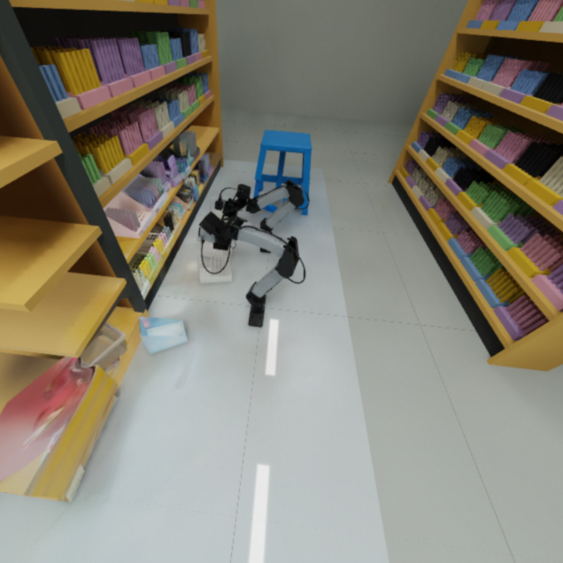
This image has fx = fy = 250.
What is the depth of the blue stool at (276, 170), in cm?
168.9
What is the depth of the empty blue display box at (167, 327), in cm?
111.1
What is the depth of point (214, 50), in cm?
176.9
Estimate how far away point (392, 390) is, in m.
0.999
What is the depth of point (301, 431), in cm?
88.4
